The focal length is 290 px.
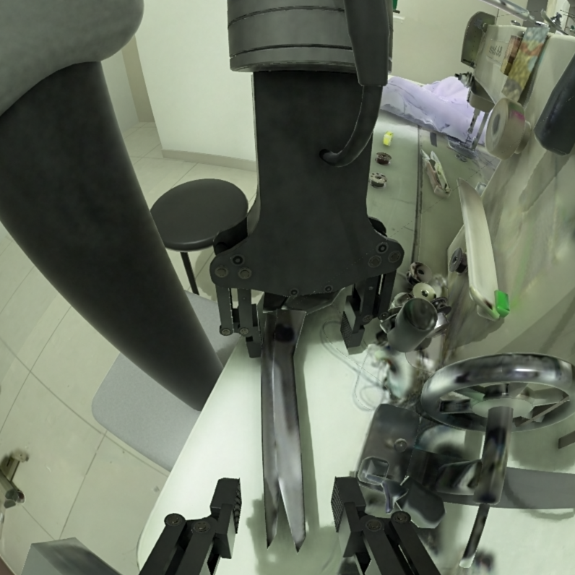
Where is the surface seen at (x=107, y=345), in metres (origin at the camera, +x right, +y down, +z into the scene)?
(-0.731, 0.236, 0.992)

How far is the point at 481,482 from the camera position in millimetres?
91

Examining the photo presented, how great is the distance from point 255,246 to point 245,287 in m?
0.022

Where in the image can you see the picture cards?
(513, 87)

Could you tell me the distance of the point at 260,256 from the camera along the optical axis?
0.119 m

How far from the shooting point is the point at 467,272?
0.186m

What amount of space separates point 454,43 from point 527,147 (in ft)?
5.210

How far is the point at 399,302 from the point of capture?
0.654 feet

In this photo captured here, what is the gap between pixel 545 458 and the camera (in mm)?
129

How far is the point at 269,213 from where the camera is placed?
0.350 feet

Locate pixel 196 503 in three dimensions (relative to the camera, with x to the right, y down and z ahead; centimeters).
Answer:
(-5.2, 12.4, 12.7)

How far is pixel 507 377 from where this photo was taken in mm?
86

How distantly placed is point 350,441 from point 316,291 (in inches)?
3.73

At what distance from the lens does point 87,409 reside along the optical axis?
83.4cm

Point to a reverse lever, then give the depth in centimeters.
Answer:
[478,261], 12.4 centimeters

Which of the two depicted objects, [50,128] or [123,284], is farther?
[123,284]

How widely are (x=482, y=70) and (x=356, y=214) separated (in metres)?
0.349

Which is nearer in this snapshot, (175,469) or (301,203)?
(301,203)

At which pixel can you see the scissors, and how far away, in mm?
(277, 385), 149 mm

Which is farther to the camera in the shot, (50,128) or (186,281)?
(186,281)

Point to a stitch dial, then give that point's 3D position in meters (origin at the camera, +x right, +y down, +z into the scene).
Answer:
(500, 120), at (0.133, -0.104, 0.122)
